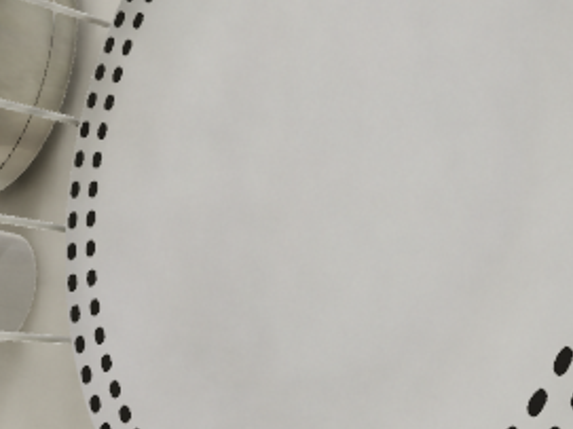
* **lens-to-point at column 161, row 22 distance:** 0.37m
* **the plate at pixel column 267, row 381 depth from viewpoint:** 0.30m
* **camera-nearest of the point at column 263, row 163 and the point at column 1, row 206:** the point at column 263, row 163
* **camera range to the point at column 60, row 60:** 0.50m
